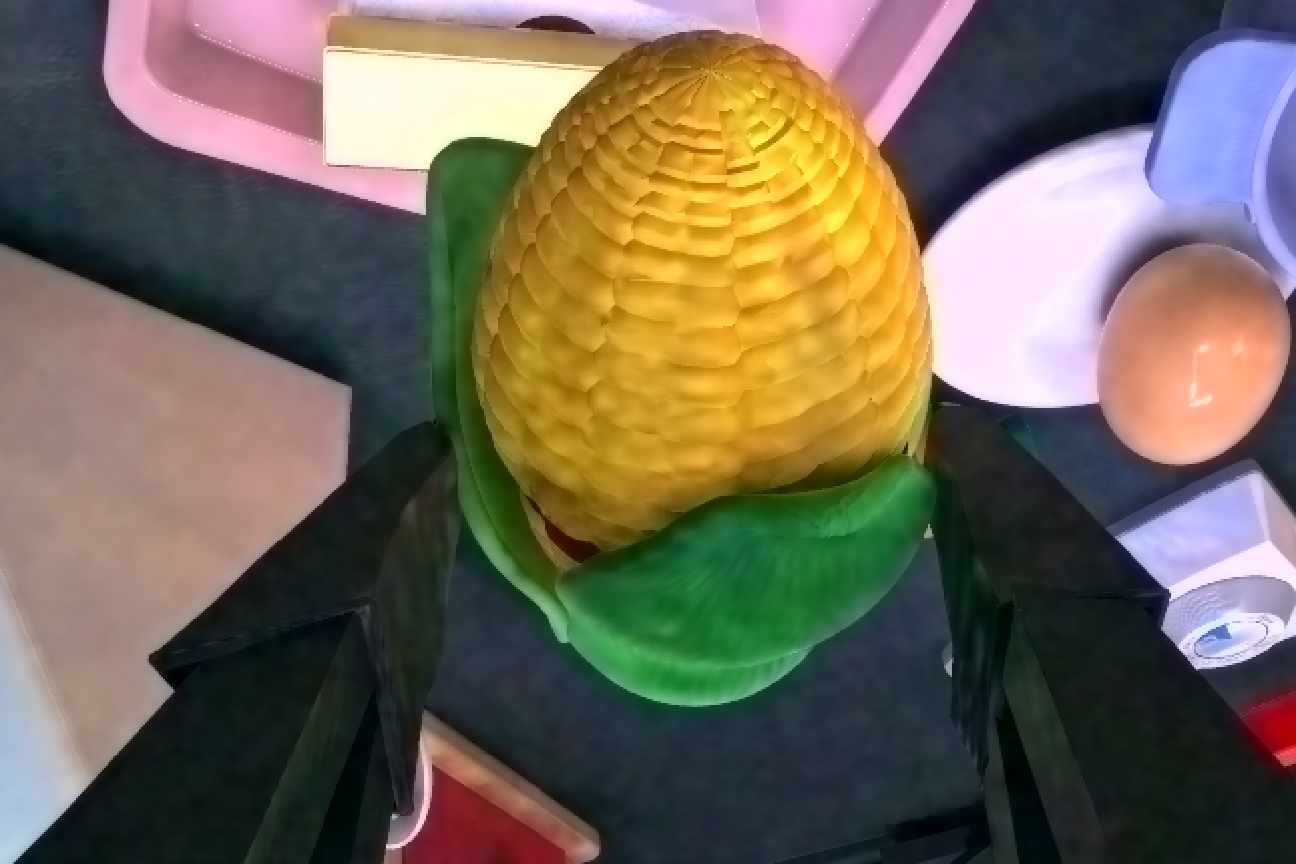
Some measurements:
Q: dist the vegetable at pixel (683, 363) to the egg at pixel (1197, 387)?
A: 25.2 centimeters
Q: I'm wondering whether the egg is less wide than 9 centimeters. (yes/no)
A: yes
